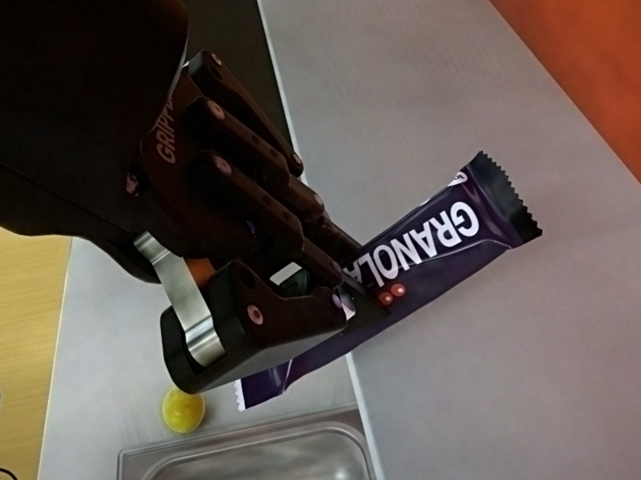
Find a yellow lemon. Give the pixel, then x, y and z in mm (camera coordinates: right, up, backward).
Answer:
(184, 418), at (-184, -242, -766)

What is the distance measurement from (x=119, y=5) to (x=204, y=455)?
2.469ft

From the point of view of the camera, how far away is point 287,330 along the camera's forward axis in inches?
5.62

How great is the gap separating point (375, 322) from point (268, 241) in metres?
0.07

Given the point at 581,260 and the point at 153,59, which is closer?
the point at 153,59

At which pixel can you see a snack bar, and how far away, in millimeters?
(454, 251), 208 millimeters

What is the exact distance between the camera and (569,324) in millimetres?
288

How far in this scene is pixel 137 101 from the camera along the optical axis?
4.80 inches

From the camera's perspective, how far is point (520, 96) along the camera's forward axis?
0.42m

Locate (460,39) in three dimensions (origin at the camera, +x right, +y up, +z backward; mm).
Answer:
(116, 165, -477)

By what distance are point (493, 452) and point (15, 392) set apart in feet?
6.48

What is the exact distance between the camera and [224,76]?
0.21 m

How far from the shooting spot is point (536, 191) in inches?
13.90

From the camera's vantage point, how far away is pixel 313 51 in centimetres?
47.5

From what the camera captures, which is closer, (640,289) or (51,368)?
(640,289)

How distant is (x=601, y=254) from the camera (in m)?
0.32

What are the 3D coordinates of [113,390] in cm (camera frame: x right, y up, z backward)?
(-31.4, -22.9, -85.7)

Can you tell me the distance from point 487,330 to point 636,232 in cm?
11.5
